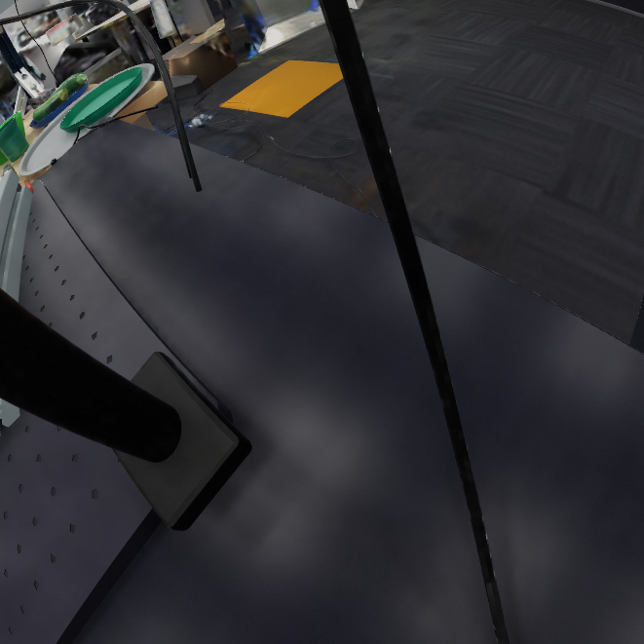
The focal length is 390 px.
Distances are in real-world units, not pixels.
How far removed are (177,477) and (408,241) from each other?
110 mm

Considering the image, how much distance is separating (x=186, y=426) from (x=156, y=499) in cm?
2.9

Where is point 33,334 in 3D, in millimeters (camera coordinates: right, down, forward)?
(-69, 3, 77)

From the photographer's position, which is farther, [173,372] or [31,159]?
[31,159]

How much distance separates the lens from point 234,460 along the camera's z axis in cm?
12.5

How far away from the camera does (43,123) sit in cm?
69.1

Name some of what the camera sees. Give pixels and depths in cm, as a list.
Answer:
- green plate (119,88): 61.3 cm

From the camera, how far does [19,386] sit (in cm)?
7.4

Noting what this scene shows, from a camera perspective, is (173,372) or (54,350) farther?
(173,372)

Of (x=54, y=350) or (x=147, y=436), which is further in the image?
(x=147, y=436)

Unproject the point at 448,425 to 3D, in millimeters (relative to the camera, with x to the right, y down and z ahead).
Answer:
(32, 27, 94)

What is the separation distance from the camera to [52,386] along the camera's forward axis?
0.081 metres

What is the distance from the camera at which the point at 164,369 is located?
5.78 inches

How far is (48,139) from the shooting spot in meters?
0.615

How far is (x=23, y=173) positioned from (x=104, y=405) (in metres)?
0.702

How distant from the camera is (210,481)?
0.121 metres

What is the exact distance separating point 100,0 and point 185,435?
0.987 feet

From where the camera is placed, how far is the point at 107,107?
534 millimetres
